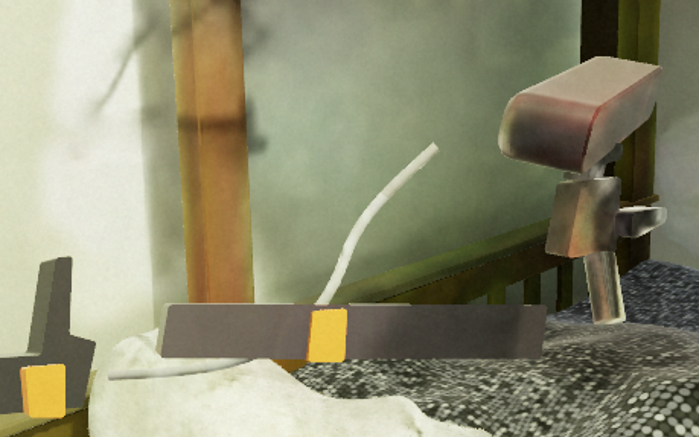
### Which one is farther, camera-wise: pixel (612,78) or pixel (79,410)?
Pixel (79,410) is the farther one.

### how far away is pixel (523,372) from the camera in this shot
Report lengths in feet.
Somewhere near 4.6 ft.

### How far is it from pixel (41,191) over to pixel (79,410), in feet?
The distance is about 0.9 ft.

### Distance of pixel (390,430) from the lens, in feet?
Pixel (390,430) sits about 3.9 ft away.

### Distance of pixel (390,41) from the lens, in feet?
5.9 ft.

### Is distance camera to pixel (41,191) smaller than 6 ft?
Yep.

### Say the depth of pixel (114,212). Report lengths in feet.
It's roughly 4.8 ft from the lens.

